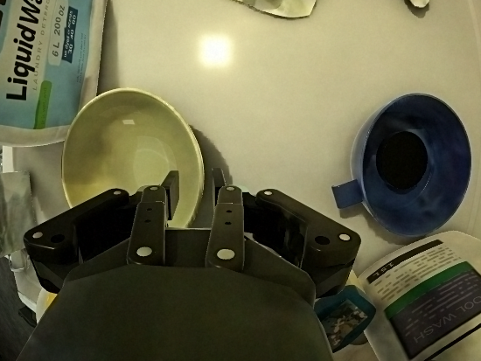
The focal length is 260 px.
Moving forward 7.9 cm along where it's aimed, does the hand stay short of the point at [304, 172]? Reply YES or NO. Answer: NO.
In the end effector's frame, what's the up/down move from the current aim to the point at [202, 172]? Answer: Up by 0.3 cm.
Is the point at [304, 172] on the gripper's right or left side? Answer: Right.
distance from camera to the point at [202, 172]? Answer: 18.2 cm.
